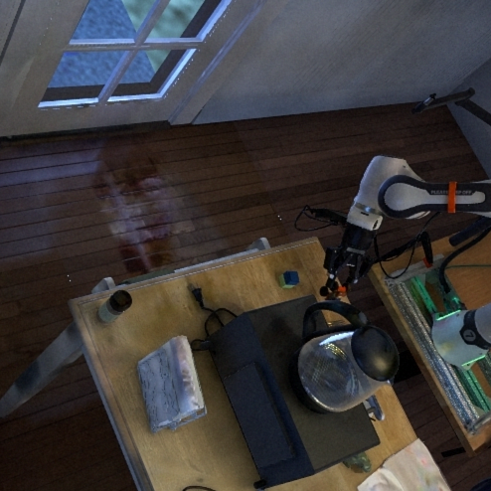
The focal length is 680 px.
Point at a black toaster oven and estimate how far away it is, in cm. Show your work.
Position in the image: (252, 398)
Opposite edges: (263, 307), (326, 468)
Span in pixels = sqrt((326 - 263)^2 + (468 - 307)^2) = 173 px
Actual span: about 35.5 cm
Distance = focal length * actual span / span in pixels = 680 * 35.5 / 173 = 139.5 cm
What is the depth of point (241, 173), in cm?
321.4
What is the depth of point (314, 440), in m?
1.388
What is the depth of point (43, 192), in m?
2.679
